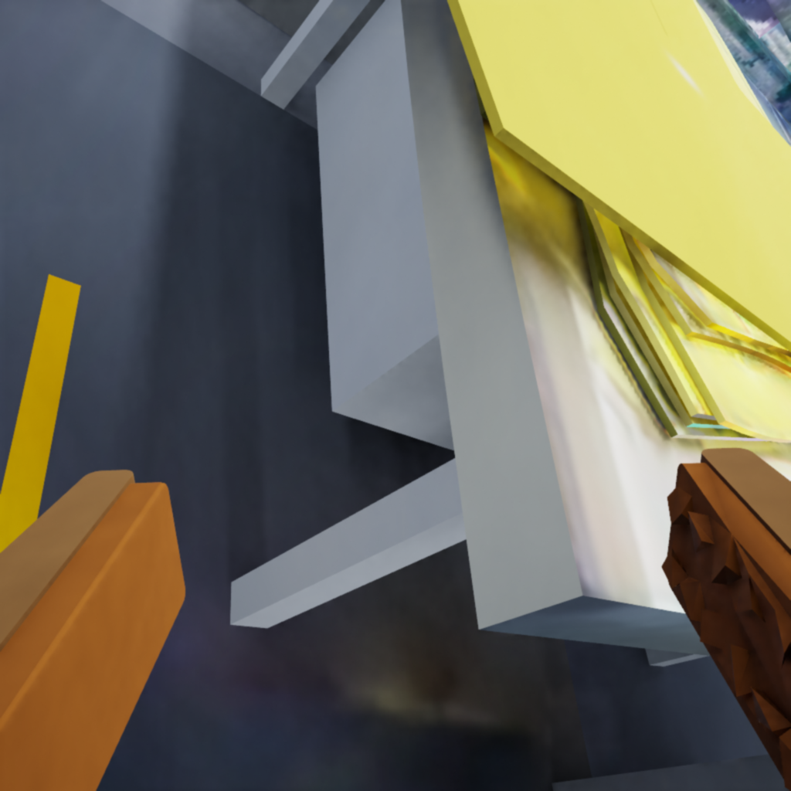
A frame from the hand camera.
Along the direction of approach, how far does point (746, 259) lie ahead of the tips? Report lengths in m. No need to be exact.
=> 0.30 meters
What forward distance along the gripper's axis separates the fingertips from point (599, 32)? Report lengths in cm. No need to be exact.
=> 36 centimeters
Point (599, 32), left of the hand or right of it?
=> right
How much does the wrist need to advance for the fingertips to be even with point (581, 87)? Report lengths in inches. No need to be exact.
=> 11 inches
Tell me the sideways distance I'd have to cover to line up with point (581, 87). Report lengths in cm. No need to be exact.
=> right: 7 centimeters
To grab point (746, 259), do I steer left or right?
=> right
